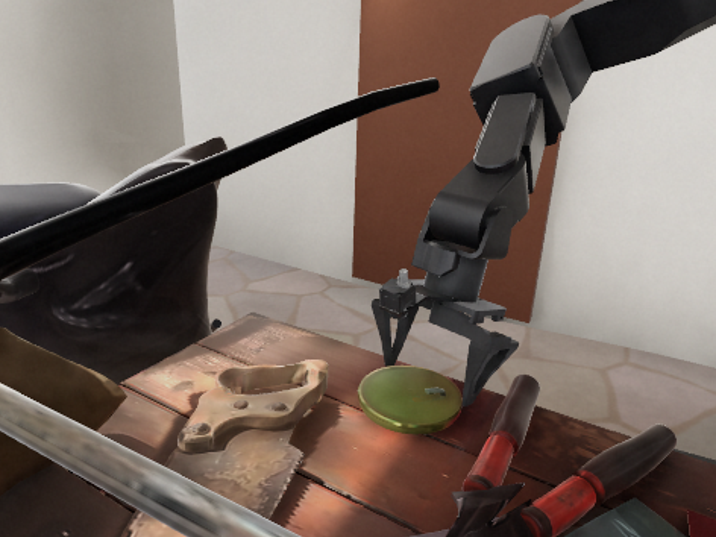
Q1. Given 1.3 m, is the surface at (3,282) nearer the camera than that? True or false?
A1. True

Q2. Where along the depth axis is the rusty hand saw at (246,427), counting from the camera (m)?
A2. 0.513

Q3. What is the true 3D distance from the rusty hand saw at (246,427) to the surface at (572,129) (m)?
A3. 2.009

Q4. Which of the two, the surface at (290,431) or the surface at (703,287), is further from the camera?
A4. surface at (703,287)

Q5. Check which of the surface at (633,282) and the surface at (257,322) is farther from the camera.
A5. surface at (633,282)

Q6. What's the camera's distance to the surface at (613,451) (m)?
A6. 0.485

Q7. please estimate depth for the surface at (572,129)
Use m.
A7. 2.183

